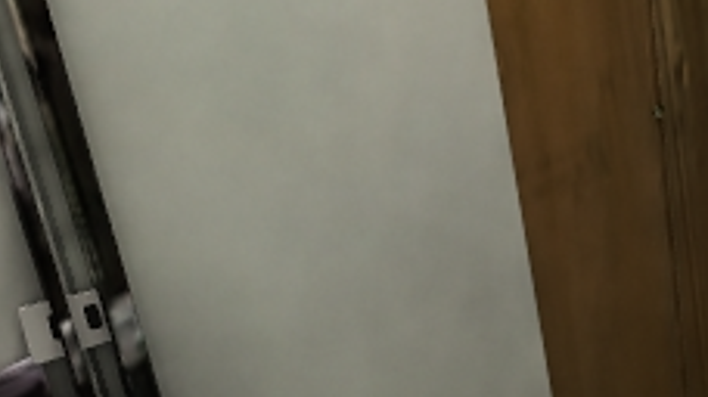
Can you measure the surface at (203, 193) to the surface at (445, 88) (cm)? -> 30 centimetres
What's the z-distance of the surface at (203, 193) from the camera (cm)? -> 142 centimetres
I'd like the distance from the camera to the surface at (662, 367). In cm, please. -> 210 centimetres
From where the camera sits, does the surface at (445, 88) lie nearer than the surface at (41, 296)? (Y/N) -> N
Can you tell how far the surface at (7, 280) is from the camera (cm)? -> 132 centimetres
